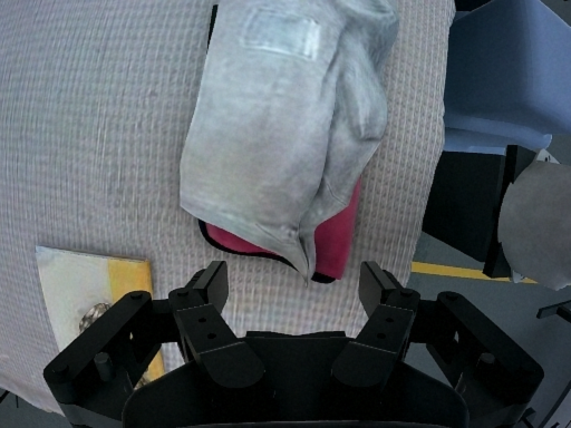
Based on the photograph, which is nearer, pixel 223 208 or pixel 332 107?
pixel 332 107

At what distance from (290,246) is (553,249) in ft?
0.92

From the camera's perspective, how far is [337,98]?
193 mm

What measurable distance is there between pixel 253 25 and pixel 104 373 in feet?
0.72

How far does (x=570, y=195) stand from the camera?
0.649 feet

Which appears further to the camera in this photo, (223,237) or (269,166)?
(223,237)

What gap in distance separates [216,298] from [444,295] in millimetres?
99

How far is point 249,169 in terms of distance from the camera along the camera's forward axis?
19.5 cm

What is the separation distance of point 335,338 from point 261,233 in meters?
0.13

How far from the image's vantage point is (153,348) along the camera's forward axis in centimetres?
9.7

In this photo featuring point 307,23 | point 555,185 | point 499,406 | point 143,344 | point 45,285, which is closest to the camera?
point 499,406

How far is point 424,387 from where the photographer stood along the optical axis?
0.06 metres

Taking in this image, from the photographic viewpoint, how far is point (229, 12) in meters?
0.18

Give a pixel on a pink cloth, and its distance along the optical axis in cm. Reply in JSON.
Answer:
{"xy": [338, 225], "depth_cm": 24.4}

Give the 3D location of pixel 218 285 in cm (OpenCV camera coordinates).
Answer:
(-3.2, 3.4, 13.0)

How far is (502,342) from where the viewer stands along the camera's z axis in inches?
2.53

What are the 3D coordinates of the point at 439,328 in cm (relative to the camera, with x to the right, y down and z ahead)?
(6.0, 4.4, 9.5)

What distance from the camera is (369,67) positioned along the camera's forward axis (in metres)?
0.20
